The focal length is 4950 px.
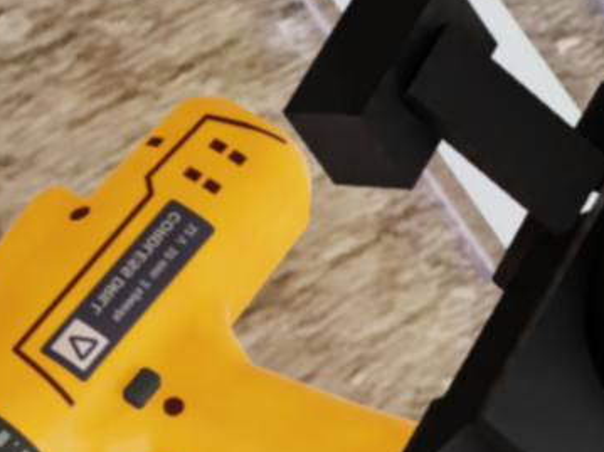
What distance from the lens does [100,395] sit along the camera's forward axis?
1225mm

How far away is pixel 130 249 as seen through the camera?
124.3cm

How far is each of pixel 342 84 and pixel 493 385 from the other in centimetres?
7.3

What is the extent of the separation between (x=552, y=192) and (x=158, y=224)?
0.664 ft

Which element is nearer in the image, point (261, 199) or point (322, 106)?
point (322, 106)

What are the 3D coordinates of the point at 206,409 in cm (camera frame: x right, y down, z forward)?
(-2.4, 4.5, 122.6)

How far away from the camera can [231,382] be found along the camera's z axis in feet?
4.036

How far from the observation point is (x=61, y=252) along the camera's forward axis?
1244 mm

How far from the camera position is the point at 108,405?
122.5cm

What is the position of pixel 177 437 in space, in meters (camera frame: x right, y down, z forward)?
(-0.031, 0.052, 1.224)

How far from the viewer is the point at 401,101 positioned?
105.7 cm

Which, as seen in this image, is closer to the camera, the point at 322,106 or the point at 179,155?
the point at 322,106

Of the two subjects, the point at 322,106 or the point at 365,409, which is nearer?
the point at 322,106

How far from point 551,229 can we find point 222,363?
0.599 feet

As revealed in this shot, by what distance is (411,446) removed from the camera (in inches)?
42.72

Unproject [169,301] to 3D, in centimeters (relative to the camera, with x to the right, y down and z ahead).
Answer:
(-3.3, 1.9, 123.8)

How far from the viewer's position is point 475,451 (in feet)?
3.537

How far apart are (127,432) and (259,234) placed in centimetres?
6.8

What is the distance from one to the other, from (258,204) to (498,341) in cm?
17.6

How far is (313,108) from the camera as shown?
1.058m
